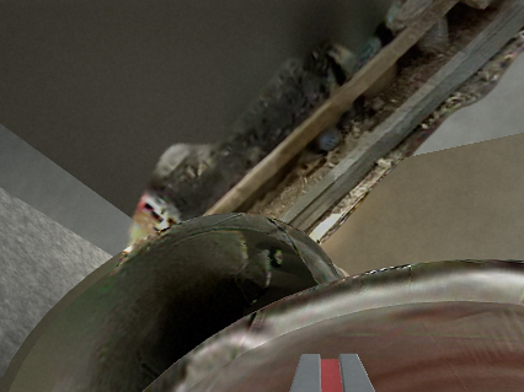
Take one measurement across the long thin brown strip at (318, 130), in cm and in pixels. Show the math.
Actual size ≈ 9.4 cm
Opposite edges: (306, 118), (328, 141)
Size in the image = sqrt((328 - 306)^2 + (141 - 118)^2) = 32 px
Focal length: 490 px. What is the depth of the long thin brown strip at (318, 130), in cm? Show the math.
Depth = focal length * actual size / size in the image = 490 * 9.4 / 32 = 143.9 cm
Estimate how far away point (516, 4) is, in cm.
141.8
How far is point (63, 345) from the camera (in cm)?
74.2
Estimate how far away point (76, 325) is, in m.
0.75
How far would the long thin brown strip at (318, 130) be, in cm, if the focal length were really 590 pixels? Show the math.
Depth = focal length * actual size / size in the image = 590 * 9.4 / 32 = 173.3 cm
